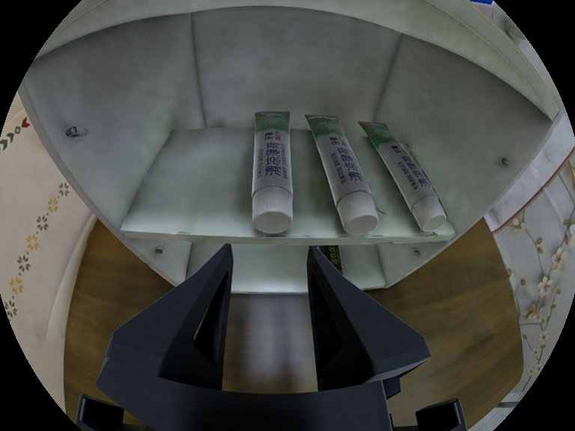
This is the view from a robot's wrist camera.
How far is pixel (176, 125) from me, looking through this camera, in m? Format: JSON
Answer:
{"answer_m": 0.215}
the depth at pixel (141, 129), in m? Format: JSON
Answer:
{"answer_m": 0.145}
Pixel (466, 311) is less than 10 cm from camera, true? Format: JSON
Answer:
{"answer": false}
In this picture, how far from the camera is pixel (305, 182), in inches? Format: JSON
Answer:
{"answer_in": 6.7}
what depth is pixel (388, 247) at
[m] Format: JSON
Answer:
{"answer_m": 0.283}
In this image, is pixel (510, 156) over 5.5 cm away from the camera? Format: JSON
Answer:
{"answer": true}
